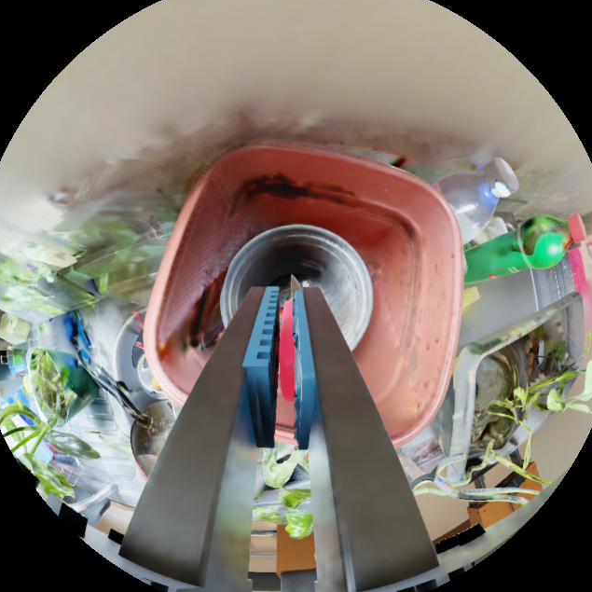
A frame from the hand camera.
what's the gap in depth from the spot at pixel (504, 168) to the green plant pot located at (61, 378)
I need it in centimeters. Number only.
9.1

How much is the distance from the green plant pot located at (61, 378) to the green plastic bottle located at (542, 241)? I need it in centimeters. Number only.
70.2

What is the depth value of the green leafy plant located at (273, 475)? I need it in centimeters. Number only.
23.6

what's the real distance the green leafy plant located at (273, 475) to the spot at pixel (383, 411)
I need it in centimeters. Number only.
20.1

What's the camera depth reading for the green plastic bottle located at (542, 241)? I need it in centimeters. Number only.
14.9

